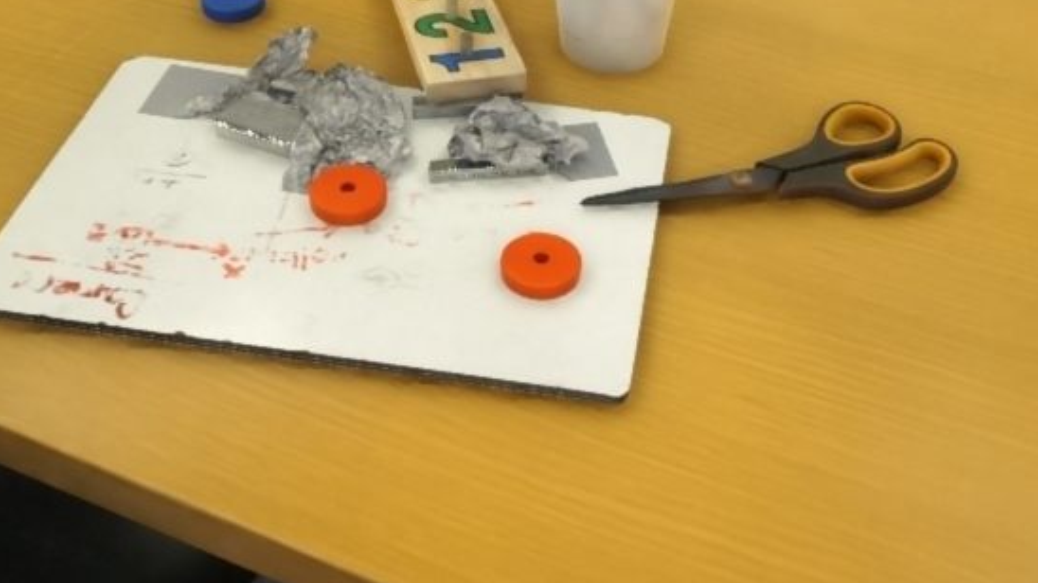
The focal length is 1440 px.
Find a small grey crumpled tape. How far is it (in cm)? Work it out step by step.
Pixel: (514, 123)
Edge pixels: (462, 124), (588, 147)
Size in the image = sqrt((588 - 462)^2 + (147 - 124)^2) = 128 px
True size ≈ 6.6 cm
Distance = focal length * true size / size in the image = 1440 * 6.6 / 128 = 74.2 cm
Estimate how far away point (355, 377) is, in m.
0.616
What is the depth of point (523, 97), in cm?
75.6
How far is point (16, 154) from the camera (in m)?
0.729
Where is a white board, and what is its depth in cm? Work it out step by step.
Pixel: (186, 203)
Edge pixels: (42, 175), (649, 260)
Size in the image = sqrt((649 - 42)^2 + (260 - 175)^2) = 613 px
True size ≈ 29.9 cm
Distance = focal length * true size / size in the image = 1440 * 29.9 / 613 = 70.2 cm
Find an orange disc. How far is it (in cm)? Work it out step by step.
Pixel: (370, 186)
Edge pixels: (308, 195), (387, 195)
Size in the image = 387 - 308 = 79 px
True size ≈ 3.7 cm
Distance = focal length * true size / size in the image = 1440 * 3.7 / 79 = 67.4 cm
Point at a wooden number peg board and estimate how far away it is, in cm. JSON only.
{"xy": [438, 38], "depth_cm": 77.9}
